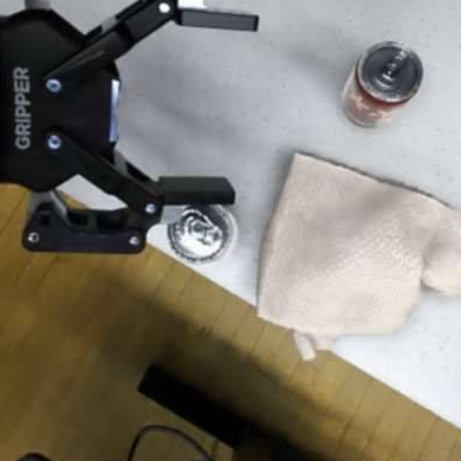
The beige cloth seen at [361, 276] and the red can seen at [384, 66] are 0.185 m apart.
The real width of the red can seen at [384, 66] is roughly 0.058 m.
